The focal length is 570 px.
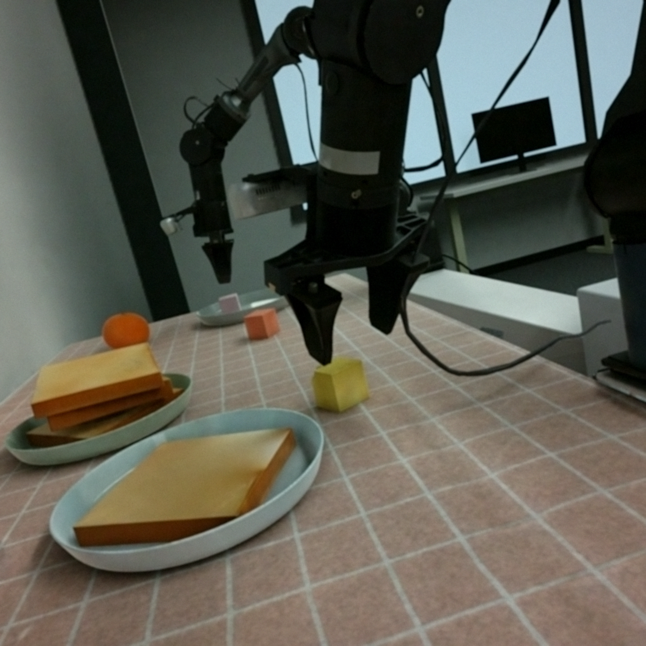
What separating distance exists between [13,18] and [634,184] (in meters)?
1.621

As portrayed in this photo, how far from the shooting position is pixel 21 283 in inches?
39.72

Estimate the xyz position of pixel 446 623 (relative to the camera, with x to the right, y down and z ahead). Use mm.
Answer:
(50, 121, 229)

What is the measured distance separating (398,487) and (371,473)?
0.028m

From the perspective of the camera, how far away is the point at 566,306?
824 millimetres

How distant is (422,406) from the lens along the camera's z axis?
44.6cm

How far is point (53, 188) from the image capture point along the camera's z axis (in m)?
1.388

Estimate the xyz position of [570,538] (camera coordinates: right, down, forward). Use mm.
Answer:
(113, 99, 261)

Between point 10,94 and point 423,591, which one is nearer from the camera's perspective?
point 423,591

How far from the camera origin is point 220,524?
12.47 inches

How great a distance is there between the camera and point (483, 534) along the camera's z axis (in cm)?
27.8

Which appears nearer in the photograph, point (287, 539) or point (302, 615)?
point (302, 615)

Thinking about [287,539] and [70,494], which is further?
[70,494]

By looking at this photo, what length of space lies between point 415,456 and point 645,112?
264 mm

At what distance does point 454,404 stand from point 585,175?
0.188 metres

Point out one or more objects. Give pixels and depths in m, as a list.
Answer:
- pale green plate (142, 428): 0.507 m
- orange block (268, 321): 0.799 m
- yellow block (339, 387): 0.469 m

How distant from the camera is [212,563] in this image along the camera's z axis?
30.6cm

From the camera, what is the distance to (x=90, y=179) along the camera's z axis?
1860mm
